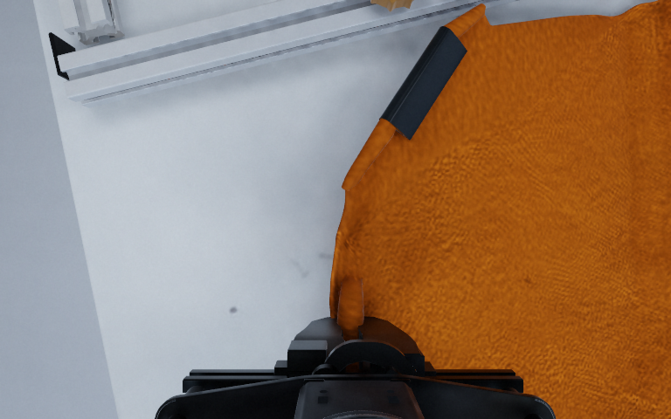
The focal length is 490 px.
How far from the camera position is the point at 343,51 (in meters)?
0.237

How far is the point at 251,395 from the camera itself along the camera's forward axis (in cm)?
12.5

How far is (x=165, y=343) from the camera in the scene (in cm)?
23.4

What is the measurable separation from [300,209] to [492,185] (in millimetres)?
88

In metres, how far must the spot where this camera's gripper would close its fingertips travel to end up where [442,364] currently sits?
0.042

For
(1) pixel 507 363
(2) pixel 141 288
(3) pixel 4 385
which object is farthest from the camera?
(3) pixel 4 385

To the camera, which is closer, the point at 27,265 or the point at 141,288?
the point at 141,288

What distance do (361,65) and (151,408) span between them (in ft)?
0.633

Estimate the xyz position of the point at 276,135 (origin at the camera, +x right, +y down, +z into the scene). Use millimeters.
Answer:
(-28, -36, 237)

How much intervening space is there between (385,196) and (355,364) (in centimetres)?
6.4

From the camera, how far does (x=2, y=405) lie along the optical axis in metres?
0.959

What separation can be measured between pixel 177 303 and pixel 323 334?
10.1 centimetres

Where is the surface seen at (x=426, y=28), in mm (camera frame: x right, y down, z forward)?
(44, -88, 238)

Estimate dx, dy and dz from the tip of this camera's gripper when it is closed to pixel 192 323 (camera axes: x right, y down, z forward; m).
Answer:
(-0.074, 0.000, 0.045)

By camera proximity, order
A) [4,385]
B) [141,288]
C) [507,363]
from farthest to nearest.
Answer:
1. [4,385]
2. [141,288]
3. [507,363]

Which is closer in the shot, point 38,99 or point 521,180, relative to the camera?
point 521,180

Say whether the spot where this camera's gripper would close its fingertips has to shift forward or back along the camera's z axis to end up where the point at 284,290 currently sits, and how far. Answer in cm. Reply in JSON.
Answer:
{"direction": "forward", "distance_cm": 4.5}

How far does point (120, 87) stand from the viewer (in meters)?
0.221

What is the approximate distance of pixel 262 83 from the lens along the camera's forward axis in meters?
0.237

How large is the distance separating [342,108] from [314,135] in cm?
1.9

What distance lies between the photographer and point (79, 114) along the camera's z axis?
23.7 centimetres

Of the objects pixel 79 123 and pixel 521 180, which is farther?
pixel 79 123

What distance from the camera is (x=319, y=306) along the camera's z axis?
0.769 feet

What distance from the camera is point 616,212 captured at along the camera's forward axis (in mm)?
228

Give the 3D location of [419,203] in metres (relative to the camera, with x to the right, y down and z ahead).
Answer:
(0.034, -0.002, 0.198)

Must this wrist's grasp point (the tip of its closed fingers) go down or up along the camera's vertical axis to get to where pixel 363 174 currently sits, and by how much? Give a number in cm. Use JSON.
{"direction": "up", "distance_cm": 6.8}

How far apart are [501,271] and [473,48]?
94 millimetres
